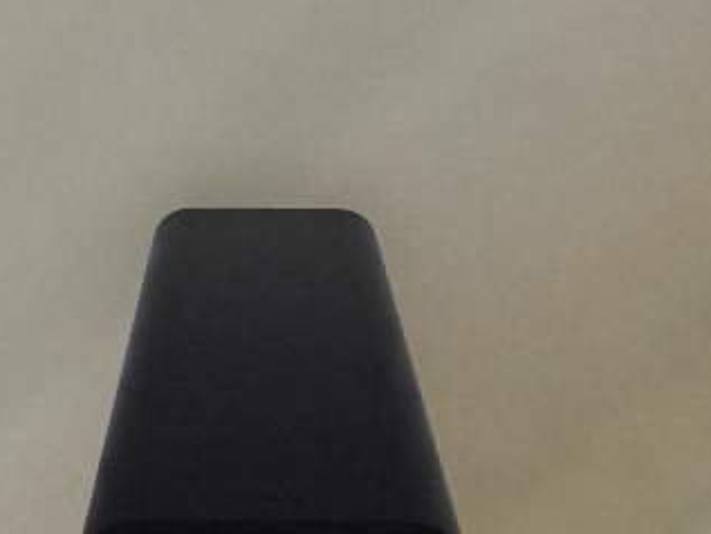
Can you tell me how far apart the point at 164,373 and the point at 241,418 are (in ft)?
0.05

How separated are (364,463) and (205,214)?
0.09 metres

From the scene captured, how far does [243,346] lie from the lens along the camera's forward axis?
16.3 centimetres

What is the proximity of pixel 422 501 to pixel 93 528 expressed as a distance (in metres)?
0.03

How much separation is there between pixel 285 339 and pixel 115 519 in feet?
0.15

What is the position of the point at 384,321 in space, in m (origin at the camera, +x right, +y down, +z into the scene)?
(0.003, 0.007, 0.174)

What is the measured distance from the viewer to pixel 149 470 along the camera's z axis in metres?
0.13

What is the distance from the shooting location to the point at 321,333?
0.17m

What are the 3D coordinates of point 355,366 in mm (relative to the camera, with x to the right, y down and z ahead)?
(0, 11, 158)

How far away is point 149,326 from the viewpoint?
0.17 meters

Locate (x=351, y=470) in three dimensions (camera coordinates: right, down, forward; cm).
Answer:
(0.0, 1.8, 13.3)

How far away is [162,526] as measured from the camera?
12.2 cm

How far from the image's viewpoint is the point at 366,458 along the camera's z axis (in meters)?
0.14

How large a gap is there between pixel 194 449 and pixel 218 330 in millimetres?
33

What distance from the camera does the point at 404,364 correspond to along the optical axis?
0.16 metres

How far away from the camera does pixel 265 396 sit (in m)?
0.15

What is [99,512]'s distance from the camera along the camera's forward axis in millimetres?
126

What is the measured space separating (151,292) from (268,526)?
2.58 inches
